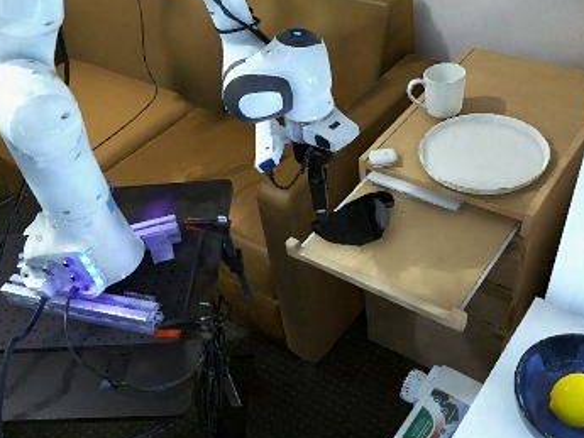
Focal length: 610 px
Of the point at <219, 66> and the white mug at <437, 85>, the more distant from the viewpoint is the point at <219, 66>.
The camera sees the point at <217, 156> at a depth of 1.92 m.
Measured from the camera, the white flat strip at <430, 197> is 1.28 m away.
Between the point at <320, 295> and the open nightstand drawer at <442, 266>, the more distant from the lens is the point at <320, 295>.
